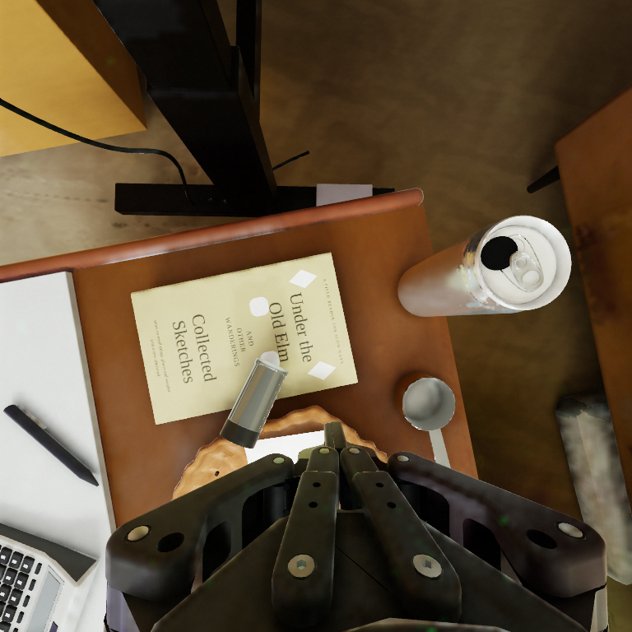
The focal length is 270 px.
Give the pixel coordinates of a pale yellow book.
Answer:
[247,318]

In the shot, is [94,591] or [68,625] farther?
[94,591]

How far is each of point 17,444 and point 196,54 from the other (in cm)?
45.5

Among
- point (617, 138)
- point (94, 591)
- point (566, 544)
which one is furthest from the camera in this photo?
point (617, 138)

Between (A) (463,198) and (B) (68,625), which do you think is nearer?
(B) (68,625)

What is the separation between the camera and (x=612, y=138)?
508 mm

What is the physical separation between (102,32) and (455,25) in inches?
36.94

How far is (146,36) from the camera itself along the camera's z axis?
0.257m

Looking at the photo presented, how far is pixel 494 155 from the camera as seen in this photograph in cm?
76.4

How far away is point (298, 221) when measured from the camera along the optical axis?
0.297 m

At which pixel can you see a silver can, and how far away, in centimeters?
(459, 271), 16.7 centimeters

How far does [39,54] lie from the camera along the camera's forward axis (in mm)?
529

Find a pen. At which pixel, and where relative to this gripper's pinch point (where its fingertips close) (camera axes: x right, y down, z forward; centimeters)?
[35,429], offset (-30.5, 4.8, 12.5)

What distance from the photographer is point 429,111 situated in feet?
2.511

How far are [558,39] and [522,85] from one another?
0.173m

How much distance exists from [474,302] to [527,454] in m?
0.862

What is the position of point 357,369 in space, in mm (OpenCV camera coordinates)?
(47, 61, 299)

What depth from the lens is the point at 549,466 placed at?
747 mm

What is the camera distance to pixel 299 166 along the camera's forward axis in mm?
760

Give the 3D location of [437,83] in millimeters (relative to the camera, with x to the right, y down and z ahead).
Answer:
(351, -673, 767)
